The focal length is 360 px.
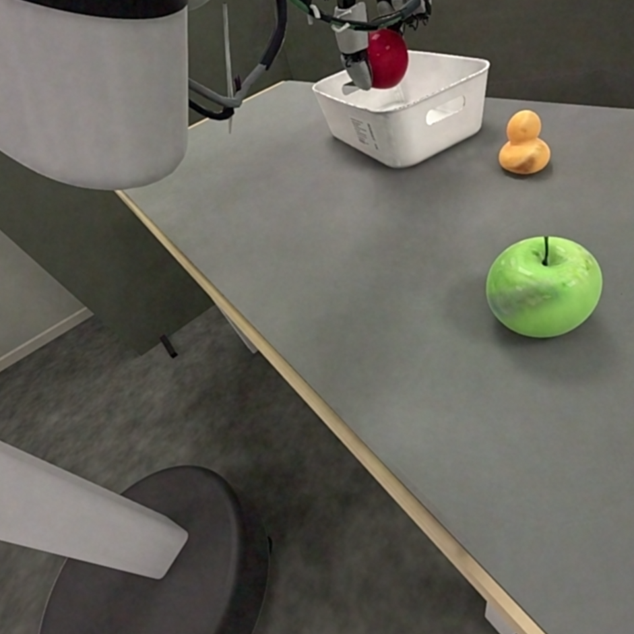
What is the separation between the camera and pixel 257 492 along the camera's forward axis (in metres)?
1.12

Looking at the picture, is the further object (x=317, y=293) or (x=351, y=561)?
(x=351, y=561)

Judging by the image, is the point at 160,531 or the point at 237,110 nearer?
the point at 160,531

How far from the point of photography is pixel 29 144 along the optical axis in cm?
13.5

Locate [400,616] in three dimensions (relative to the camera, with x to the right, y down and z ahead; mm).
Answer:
(190, 640, 832)

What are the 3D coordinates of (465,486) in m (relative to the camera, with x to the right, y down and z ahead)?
(0.100, 0.110, 0.240)

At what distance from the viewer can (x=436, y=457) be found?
25.7 centimetres

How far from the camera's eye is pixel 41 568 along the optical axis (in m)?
1.20

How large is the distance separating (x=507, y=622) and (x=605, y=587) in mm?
66

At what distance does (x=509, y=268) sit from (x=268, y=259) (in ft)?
1.00

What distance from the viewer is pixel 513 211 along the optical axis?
0.39 meters

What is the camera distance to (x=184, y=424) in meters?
1.36

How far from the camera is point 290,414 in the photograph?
1.25 meters

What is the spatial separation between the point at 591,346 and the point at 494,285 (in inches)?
3.61

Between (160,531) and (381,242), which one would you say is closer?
(381,242)

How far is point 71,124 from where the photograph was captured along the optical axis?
12.7 centimetres

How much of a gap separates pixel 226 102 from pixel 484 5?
785 mm
